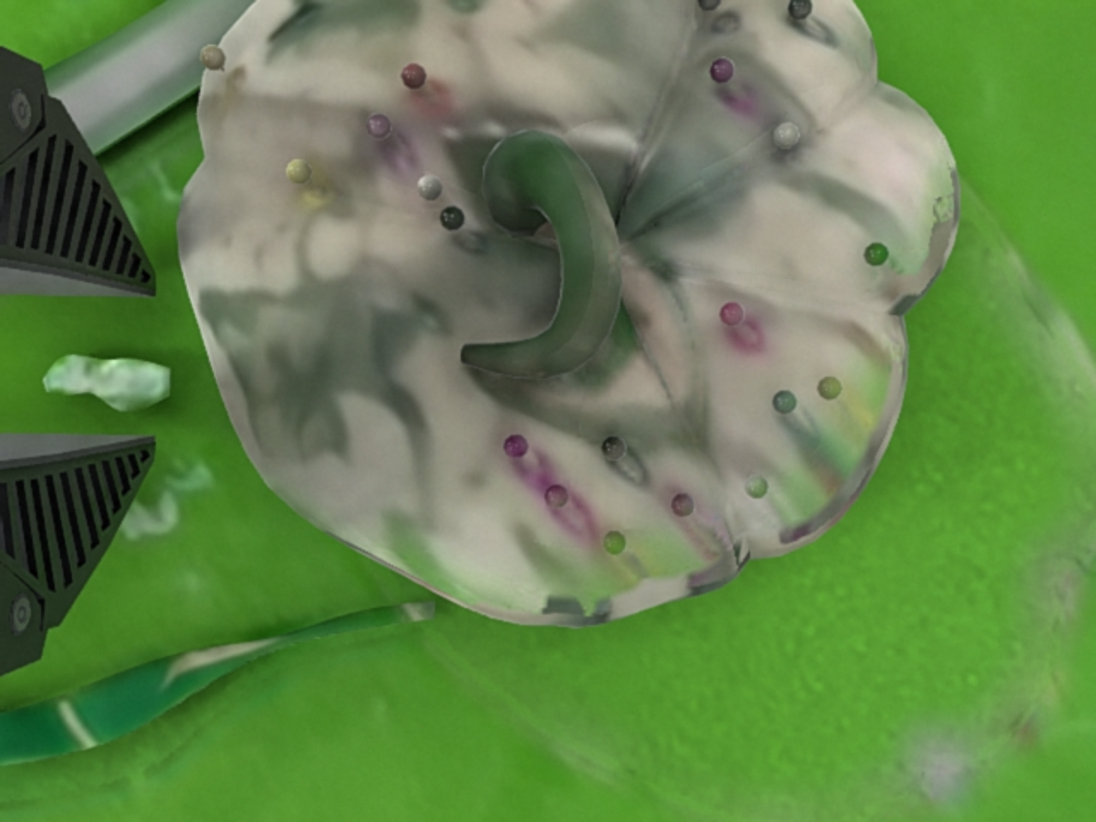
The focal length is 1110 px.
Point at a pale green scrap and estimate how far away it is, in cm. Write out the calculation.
Position in the image: (100, 379)
Opposite edges: (46, 375), (169, 390)
Apparent span = √((169 - 46)² + (390 - 375)²) = 124 px
Physical span ≈ 2.4 cm
Distance from the camera = focal length · physical span / apparent span = 1110 · 2.4 / 124 = 21.5 cm
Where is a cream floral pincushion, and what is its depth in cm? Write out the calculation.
Position in the image: (449, 343)
Opposite edges: (195, 314), (905, 314)
Apparent span = 905 - 195 = 710 px
Physical span ≈ 11.1 cm
Distance from the camera = focal length · physical span / apparent span = 1110 · 11.1 / 710 = 17.4 cm
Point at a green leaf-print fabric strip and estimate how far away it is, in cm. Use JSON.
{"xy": [96, 720], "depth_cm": 21.2}
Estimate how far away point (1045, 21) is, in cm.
22.1
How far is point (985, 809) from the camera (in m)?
0.23
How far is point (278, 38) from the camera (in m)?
0.17
